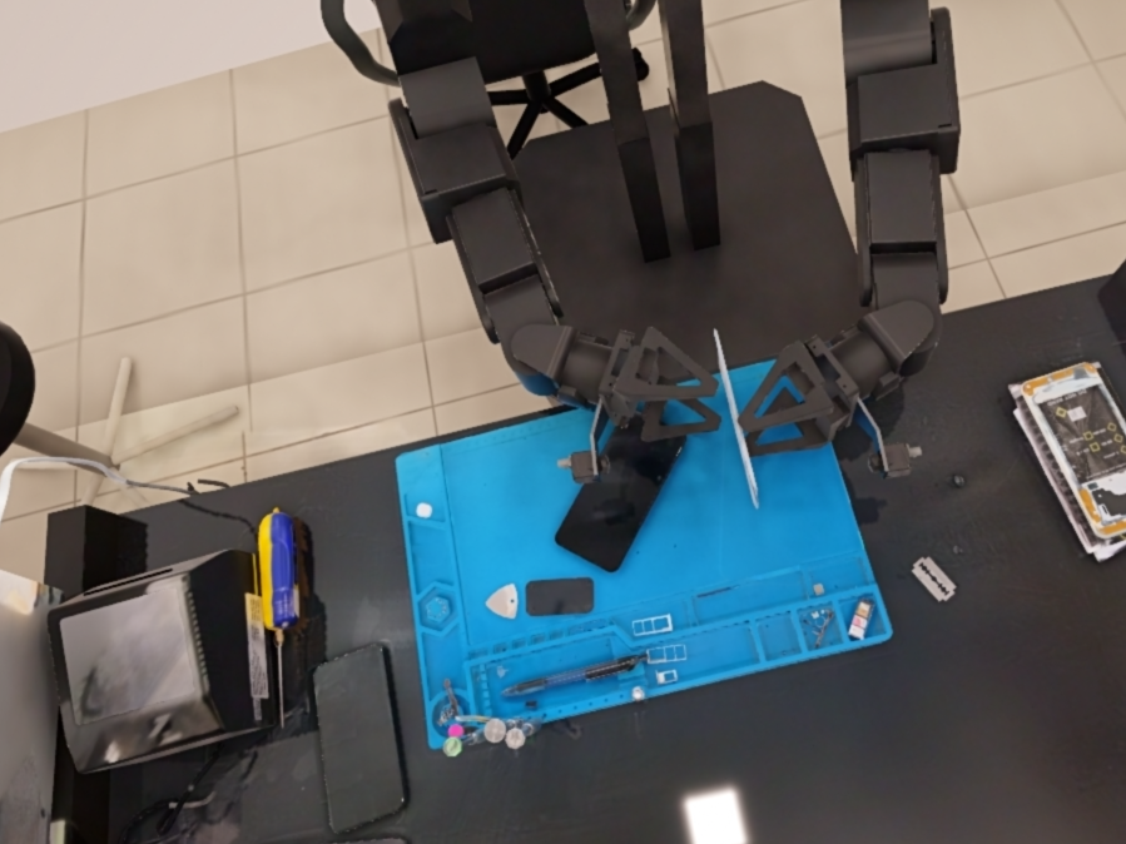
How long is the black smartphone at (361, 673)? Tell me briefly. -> Maybe 6.1 in.
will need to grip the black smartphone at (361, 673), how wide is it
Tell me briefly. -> Close to 2.9 in.
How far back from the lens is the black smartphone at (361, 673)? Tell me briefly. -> Looks like 32.9 in.
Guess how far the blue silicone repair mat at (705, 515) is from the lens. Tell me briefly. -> It's 33.7 in away.
